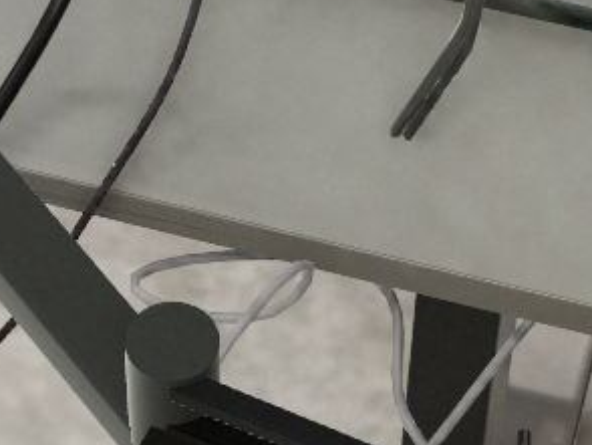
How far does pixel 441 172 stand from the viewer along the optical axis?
4.423 ft

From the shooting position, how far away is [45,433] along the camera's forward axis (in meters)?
2.41

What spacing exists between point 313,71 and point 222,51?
0.04 meters

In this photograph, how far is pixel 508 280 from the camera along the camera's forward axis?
51.84 inches

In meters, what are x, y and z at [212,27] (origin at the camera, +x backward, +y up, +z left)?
(-1.390, 0.084, 0.036)

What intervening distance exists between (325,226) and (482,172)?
72 mm

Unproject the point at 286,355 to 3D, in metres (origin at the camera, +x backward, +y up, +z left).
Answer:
(-2.449, -0.100, 0.007)

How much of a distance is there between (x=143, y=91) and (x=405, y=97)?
0.11m

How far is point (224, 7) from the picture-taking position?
1397 millimetres

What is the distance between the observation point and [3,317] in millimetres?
2467

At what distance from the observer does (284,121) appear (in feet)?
4.47

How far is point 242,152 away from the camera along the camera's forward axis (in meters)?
1.35

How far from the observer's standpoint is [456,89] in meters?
1.37

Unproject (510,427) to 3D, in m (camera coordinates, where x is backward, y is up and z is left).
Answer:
(-2.281, -0.144, -0.150)

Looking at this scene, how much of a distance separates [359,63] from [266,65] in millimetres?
39

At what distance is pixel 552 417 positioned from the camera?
2286 mm
